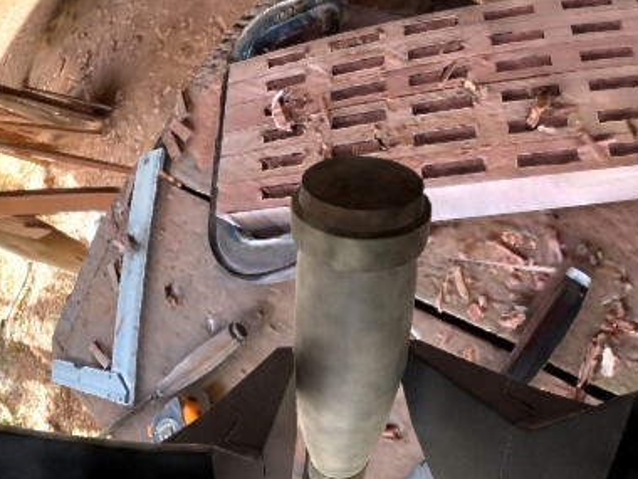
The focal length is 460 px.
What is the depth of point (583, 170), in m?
0.26
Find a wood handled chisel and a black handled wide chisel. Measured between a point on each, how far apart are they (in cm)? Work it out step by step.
Wood handled chisel: pixel (355, 311), depth ~ 8.1 cm
Black handled wide chisel: pixel (551, 323), depth ~ 28.9 cm
Gap across the image ~ 18.4 cm
Depth gap = 28.9 - 8.1 = 20.8 cm
Total distance = sqrt(gap across the image**2 + depth gap**2) = sqrt(18.4**2 + 20.8**2) = 27.8 cm
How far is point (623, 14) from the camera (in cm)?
26.8
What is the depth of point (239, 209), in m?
0.37
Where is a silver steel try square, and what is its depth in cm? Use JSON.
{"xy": [126, 352], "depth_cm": 47.5}
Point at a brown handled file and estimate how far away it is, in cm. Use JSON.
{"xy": [200, 355], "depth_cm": 41.4}
